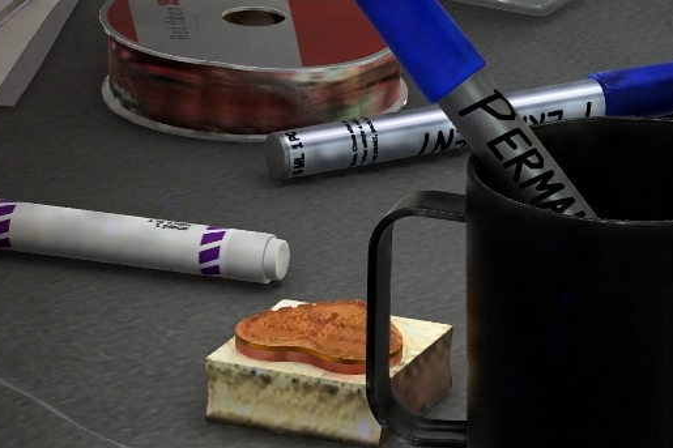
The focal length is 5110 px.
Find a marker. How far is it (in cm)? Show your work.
Pixel: (480, 115)
Edge pixels: (494, 177), (540, 142)
Size in pixels = √((540 - 494)² + (177 - 142)²) = 58 px
Physical size ≈ 1.4 cm
Depth = focal length · physical size / size in pixels = 5110 · 1.4 / 58 = 123.3 cm
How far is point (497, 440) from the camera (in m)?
1.264
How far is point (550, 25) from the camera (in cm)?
172.4
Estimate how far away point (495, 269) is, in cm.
124.8
